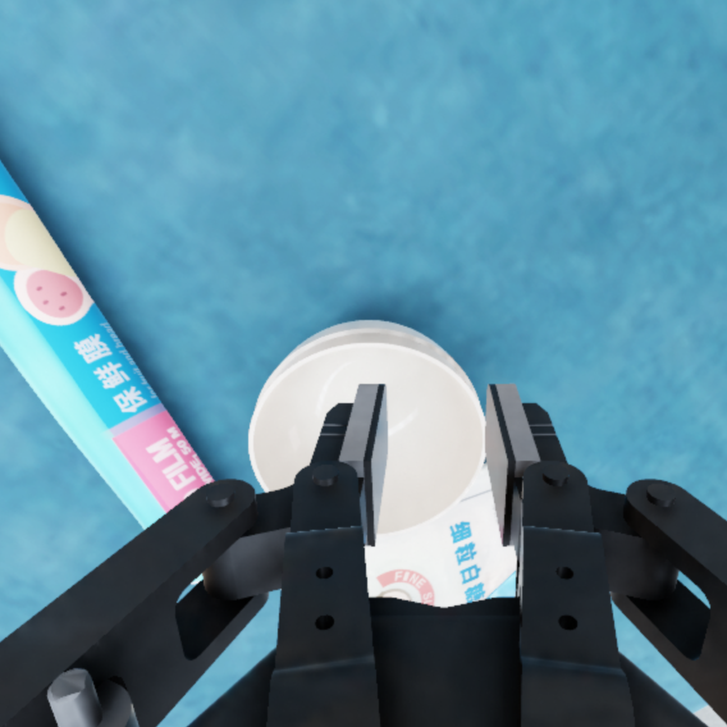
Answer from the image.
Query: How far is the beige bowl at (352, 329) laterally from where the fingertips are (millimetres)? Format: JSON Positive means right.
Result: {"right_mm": -39}
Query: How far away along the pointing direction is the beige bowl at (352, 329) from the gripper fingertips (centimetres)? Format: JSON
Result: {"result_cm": 14.5}
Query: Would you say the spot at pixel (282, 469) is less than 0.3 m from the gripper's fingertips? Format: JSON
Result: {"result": true}
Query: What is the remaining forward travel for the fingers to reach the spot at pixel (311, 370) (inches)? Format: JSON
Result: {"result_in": 7.0}
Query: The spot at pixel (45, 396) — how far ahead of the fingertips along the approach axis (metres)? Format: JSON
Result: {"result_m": 0.144}
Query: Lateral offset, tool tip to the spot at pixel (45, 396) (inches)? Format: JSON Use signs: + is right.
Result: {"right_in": -7.7}
